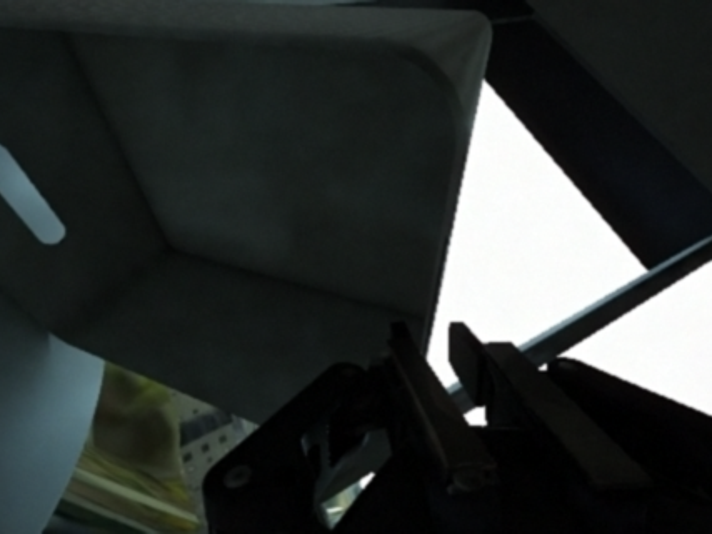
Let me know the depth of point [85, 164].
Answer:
34.0 cm
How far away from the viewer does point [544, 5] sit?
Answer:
137.7 cm
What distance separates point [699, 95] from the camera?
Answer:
105.4 cm
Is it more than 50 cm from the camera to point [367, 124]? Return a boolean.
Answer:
false
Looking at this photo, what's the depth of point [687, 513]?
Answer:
6.2 cm
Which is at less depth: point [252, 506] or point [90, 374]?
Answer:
point [252, 506]
